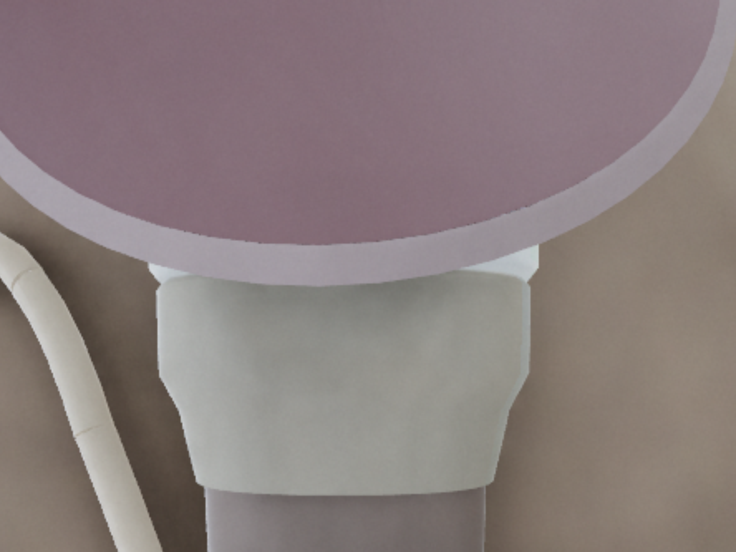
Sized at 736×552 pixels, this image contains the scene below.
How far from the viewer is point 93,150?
0.149 feet

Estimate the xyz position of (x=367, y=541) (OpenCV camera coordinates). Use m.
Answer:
(0.000, 0.040, 0.083)

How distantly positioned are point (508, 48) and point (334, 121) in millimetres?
16

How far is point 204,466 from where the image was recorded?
0.09m

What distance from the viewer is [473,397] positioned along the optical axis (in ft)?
0.28

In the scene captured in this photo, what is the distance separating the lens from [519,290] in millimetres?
89

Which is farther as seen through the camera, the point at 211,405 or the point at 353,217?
the point at 211,405

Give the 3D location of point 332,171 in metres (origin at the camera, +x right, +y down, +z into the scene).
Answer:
(-0.003, -0.008, 0.045)

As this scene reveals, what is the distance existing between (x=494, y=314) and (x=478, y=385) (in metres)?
0.01

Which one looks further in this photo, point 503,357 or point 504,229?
point 503,357

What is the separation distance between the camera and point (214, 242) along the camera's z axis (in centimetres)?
4.4

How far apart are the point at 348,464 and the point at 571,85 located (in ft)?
0.20

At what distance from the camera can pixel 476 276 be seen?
0.09 m

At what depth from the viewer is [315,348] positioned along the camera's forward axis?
8.2 centimetres

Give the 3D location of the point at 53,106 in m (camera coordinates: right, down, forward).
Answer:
(-0.028, -0.016, 0.046)

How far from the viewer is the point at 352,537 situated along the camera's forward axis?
0.271 feet

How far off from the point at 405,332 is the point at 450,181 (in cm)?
4.0

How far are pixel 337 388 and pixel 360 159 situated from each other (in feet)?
0.15

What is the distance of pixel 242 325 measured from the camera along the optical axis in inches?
3.26

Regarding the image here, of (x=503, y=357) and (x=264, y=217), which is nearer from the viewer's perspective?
(x=264, y=217)
